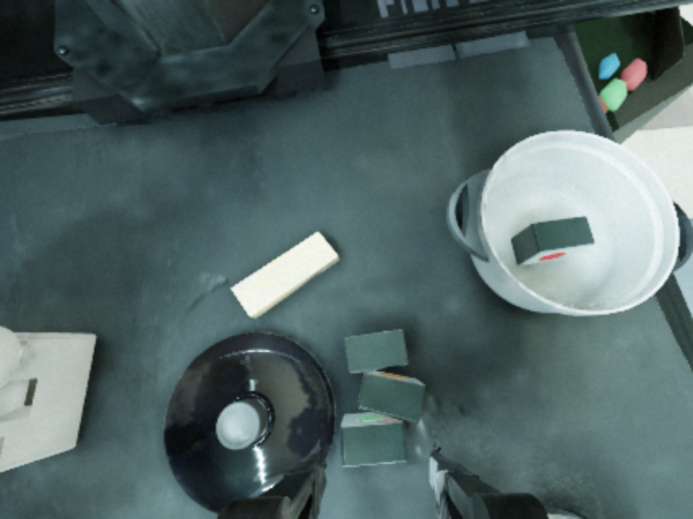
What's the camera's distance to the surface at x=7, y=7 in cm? Approx. 34.9 cm.
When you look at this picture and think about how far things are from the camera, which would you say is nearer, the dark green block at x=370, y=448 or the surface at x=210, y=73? The dark green block at x=370, y=448.
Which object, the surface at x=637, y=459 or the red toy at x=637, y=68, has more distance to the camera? The red toy at x=637, y=68.
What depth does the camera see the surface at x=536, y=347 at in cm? Approx. 22.8 cm.
